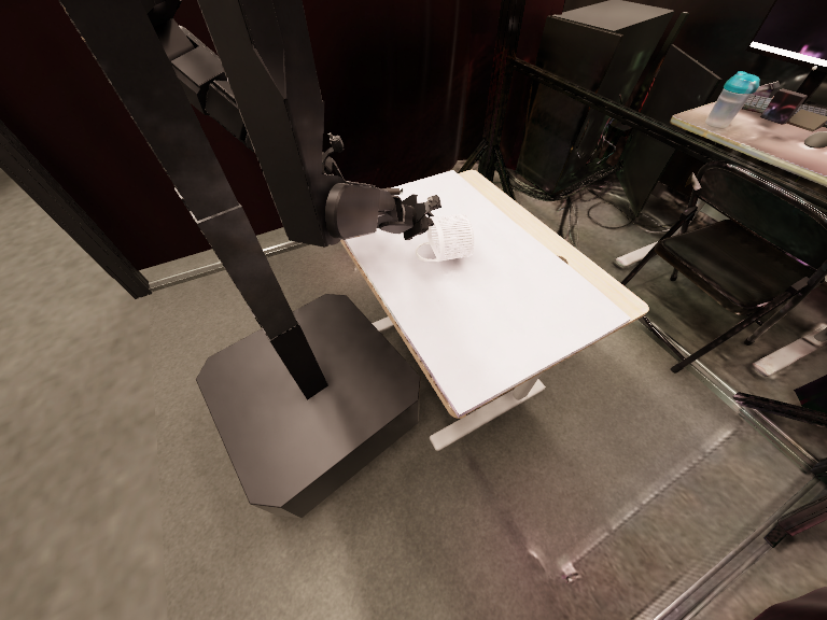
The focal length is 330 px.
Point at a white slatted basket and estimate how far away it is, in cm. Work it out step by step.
Position in the image: (442, 233)
Endpoints: (444, 215), (444, 260)
Span in pixels = 260 − 215 = 45 px
Actual span ≈ 11.9 cm
Depth = focal length × actual span / span in pixels = 330 × 11.9 / 45 = 87.3 cm
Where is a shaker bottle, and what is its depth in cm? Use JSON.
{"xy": [739, 87], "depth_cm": 112.5}
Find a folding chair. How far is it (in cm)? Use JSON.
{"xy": [744, 247], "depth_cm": 126.6}
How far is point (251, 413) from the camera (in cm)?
105.7
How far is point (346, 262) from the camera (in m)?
1.854
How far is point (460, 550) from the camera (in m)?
1.028
